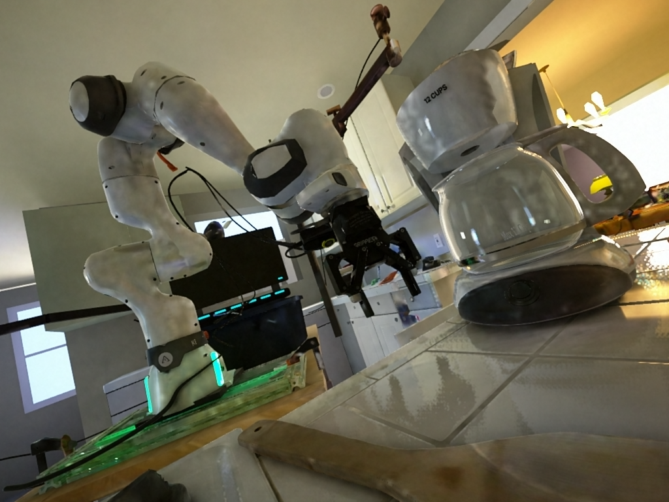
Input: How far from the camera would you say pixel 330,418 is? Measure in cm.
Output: around 21.9 centimetres
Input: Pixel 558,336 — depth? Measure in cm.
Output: around 21.9 centimetres
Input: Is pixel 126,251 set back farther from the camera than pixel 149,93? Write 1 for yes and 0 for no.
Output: 1
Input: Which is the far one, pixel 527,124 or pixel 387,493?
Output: pixel 527,124
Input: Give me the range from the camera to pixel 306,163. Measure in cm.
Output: around 40.9 centimetres
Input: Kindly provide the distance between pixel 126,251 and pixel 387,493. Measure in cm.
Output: around 67.7 centimetres
